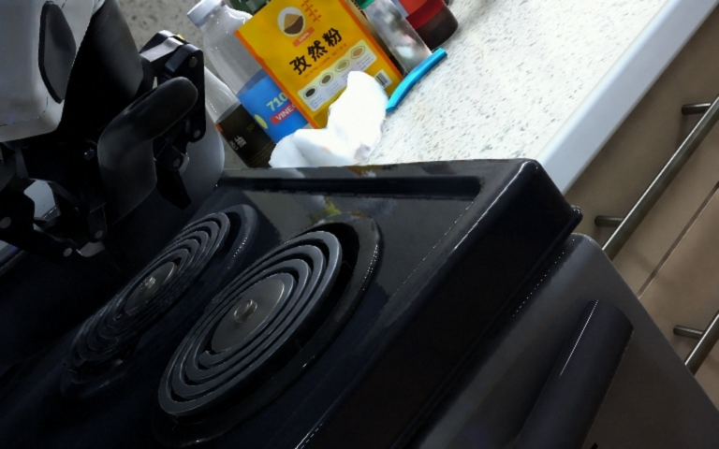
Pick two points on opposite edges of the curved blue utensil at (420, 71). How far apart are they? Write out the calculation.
Real span ≈ 9.4 cm
Edge pixels: (386, 107), (442, 49)
Apparent span = √((442 - 386)² + (107 - 49)²) = 81 px
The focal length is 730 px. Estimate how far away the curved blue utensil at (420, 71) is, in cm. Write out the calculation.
Depth = focal length × real span / apparent span = 730 × 9.4 / 81 = 84.7 cm
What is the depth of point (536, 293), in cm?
36.5
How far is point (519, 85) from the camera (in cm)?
61.0
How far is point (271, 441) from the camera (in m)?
0.325
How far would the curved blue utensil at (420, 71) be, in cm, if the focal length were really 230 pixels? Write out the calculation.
Depth = focal length × real span / apparent span = 230 × 9.4 / 81 = 26.7 cm
